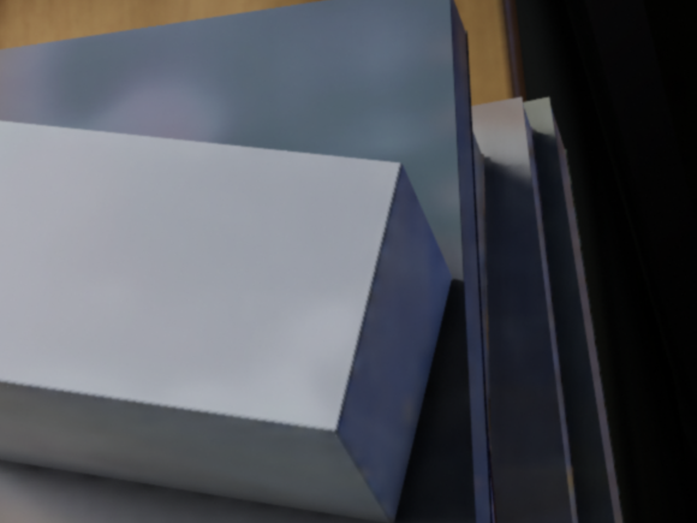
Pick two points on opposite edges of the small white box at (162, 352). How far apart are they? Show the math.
Actual size ≈ 9.2 cm
Opposite edges: (141, 483), (197, 142)
Size in the image = √((197 - 141)² + (483 - 142)²) = 346 px
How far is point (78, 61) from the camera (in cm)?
75.2
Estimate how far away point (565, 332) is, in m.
0.817
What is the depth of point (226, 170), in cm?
64.5
